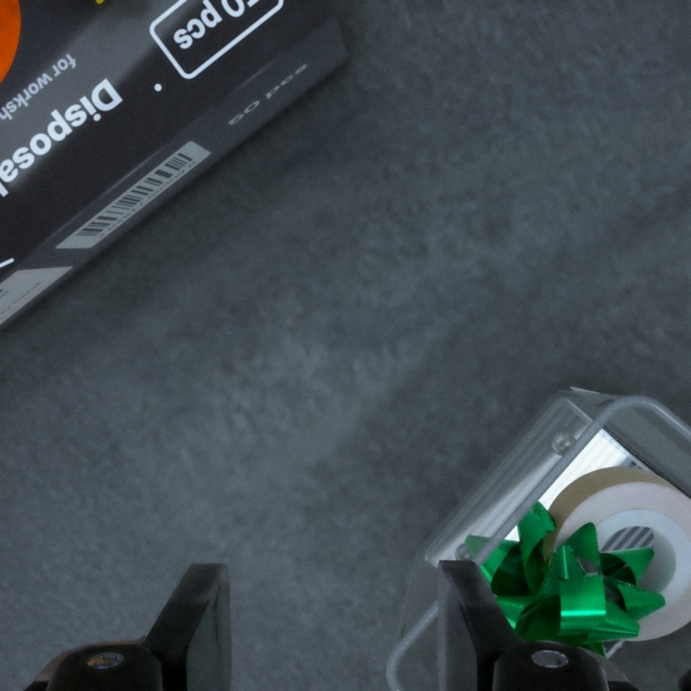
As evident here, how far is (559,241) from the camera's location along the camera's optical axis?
26.1 centimetres

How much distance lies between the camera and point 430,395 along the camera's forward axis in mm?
268

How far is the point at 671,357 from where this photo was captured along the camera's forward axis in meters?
0.265

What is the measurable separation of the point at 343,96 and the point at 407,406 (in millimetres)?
107

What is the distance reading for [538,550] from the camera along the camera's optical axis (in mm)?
263

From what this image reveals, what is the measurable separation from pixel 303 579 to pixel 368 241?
123 mm

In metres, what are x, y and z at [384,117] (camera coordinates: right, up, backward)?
(0.013, 0.076, -0.258)

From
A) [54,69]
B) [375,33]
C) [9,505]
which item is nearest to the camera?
[54,69]

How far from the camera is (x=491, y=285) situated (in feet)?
0.864

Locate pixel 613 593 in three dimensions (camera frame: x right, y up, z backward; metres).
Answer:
(0.087, -0.080, -0.250)

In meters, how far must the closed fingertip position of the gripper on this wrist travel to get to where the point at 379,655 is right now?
0.164

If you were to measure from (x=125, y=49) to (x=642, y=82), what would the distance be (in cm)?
16.3

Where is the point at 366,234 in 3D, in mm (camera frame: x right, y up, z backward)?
(7, 38, -263)

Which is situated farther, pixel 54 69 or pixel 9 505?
pixel 9 505

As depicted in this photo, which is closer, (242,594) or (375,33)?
(375,33)

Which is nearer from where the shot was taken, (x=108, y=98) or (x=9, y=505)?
(x=108, y=98)

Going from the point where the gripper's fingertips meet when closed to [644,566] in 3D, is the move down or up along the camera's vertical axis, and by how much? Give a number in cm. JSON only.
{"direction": "down", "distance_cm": 2.4}

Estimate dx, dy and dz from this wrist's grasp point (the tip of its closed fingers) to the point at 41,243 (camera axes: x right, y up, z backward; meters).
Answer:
(-0.080, 0.074, -0.076)

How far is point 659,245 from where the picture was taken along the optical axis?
0.851 feet

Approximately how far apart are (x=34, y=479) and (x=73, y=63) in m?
0.148

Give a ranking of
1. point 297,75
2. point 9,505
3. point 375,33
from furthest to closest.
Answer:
point 9,505, point 375,33, point 297,75

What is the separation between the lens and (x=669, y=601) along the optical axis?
0.250 metres

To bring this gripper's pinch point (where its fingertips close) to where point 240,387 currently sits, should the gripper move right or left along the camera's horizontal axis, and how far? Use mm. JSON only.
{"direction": "left", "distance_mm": 35}

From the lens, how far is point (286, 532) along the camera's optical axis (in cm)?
27.6

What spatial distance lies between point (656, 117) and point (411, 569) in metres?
0.175

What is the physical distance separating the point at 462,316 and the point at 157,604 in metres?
0.151

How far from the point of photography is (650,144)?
257mm
